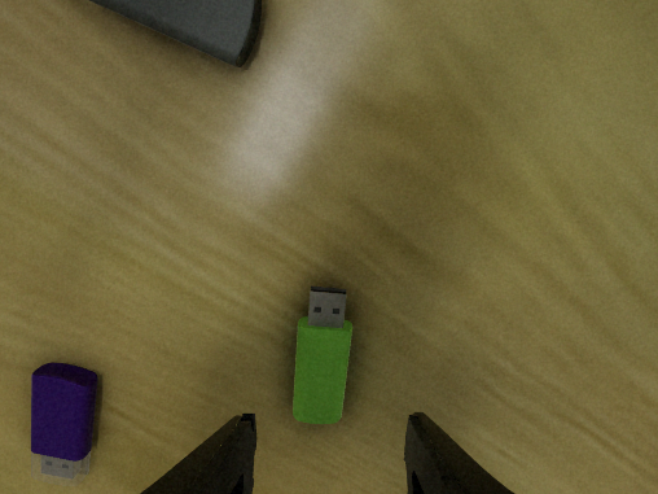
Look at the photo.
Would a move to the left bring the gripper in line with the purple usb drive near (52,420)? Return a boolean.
True

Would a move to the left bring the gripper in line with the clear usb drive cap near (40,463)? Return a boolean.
True

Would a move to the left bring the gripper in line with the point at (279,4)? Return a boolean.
True

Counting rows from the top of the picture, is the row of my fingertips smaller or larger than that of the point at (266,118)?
Larger

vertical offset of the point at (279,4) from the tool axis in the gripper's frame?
Up 4.1 inches

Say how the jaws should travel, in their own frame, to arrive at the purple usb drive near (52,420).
Left 4.0 inches, then down 0.9 inches, then forward 1.2 inches

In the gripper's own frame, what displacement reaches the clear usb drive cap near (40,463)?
Left 4.4 inches, then down 1.7 inches, then forward 1.2 inches

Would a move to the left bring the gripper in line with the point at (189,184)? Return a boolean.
True

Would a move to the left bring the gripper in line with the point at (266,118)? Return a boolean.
True

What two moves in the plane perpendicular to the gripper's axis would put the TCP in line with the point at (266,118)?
Left 0.7 inches, then up 3.1 inches

